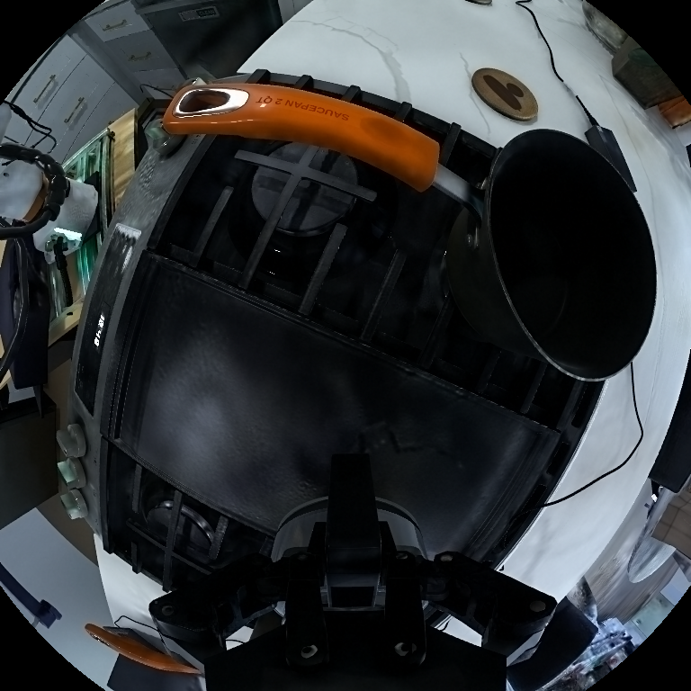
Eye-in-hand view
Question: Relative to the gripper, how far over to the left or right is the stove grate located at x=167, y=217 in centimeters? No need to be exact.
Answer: left by 19cm

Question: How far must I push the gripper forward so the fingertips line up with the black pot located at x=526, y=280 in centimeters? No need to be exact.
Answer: about 7cm

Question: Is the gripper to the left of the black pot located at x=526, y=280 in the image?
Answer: yep

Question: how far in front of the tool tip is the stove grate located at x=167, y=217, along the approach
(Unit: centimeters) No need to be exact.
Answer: about 6cm

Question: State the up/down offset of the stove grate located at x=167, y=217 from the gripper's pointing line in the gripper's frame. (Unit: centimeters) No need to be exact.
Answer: up by 25cm

